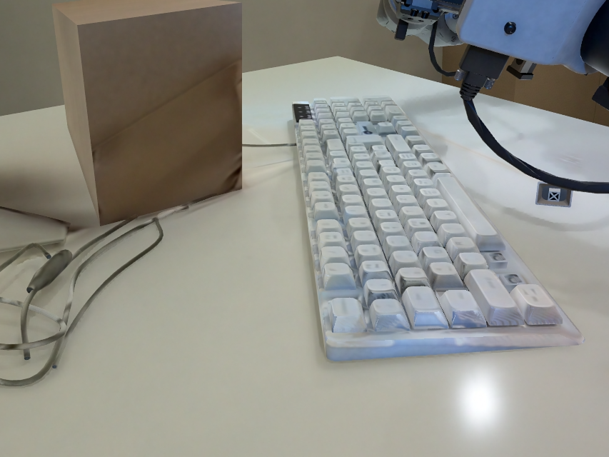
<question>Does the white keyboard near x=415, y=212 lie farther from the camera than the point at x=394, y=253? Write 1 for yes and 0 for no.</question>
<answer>1</answer>
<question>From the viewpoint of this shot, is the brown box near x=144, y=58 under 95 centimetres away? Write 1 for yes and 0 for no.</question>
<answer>1</answer>
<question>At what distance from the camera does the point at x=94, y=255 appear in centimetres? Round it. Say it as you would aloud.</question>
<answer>Forty centimetres.</answer>
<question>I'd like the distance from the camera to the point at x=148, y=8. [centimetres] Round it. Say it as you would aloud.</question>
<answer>Forty-six centimetres.</answer>
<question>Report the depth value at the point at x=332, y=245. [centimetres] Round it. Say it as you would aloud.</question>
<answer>Thirty-four centimetres.</answer>
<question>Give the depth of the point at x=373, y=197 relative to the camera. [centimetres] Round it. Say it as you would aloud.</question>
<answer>Forty centimetres.</answer>
